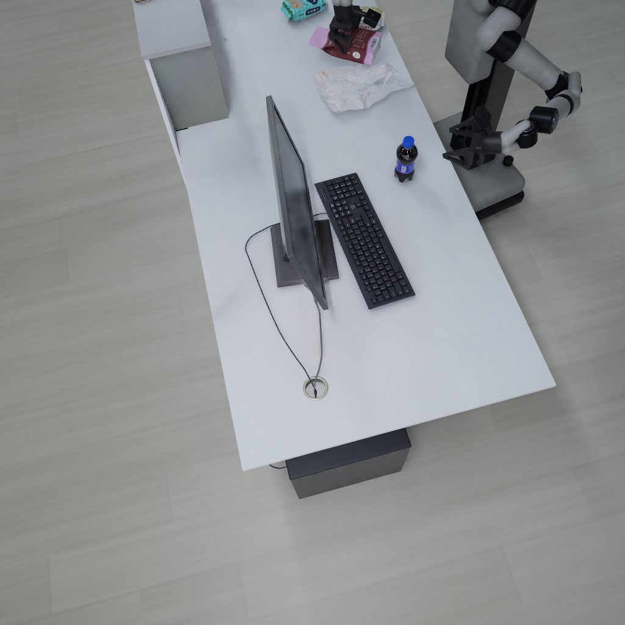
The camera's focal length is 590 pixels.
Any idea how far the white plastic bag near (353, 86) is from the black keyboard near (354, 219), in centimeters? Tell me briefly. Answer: Estimated: 50 centimetres.
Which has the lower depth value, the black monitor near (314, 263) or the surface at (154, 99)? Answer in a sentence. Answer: The black monitor near (314, 263) is closer to the camera.
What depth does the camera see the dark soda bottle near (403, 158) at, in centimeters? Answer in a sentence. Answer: It's 165 centimetres away.
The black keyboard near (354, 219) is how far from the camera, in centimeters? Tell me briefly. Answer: Roughly 168 centimetres.
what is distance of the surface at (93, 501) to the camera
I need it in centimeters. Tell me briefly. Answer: Estimated at 212 centimetres.
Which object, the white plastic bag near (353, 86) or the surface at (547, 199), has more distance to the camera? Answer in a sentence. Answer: The surface at (547, 199) is more distant.
